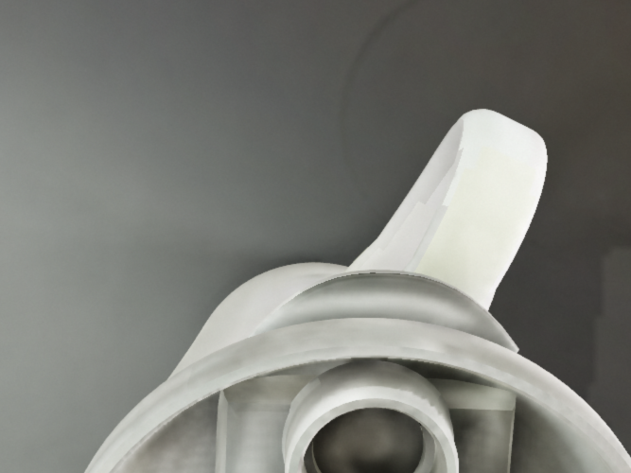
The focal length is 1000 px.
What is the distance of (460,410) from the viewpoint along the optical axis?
136 mm

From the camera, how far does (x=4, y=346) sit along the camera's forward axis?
0.888 feet

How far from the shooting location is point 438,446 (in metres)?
0.13

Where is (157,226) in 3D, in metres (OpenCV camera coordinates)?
(-0.043, -0.003, 0.268)

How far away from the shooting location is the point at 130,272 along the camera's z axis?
0.27 metres

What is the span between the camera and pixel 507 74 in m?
0.27

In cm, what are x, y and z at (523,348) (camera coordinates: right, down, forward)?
(5.7, 3.1, 27.5)

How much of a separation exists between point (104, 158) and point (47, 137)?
0.02 m

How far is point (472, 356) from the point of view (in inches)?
4.87

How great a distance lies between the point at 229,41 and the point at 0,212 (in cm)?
7.7

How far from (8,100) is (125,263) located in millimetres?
53

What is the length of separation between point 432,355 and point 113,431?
0.147 ft

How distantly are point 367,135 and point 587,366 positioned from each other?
0.09 meters

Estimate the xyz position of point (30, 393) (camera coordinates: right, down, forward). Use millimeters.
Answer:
(-79, 43, 272)

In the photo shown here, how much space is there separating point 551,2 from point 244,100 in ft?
0.28

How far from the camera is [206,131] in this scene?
26.6 centimetres

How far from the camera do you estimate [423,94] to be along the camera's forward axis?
0.27 metres

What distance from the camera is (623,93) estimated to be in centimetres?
26.7
